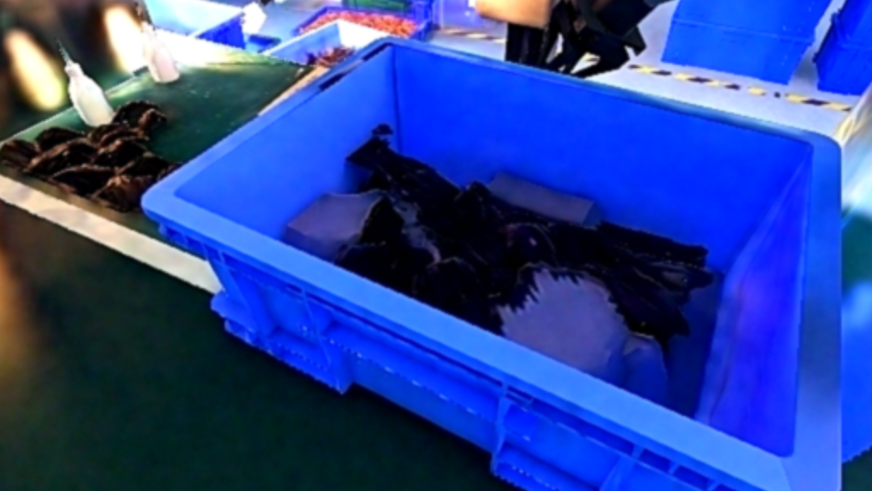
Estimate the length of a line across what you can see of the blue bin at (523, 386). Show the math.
Actual size ≈ 40.8 cm
Edge pixels: (146, 213), (841, 372)
Size in pixels = √((841 − 146)² + (372 − 213)²) = 713 px
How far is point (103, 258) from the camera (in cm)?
51.7
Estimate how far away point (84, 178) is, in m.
0.575
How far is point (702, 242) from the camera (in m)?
0.480
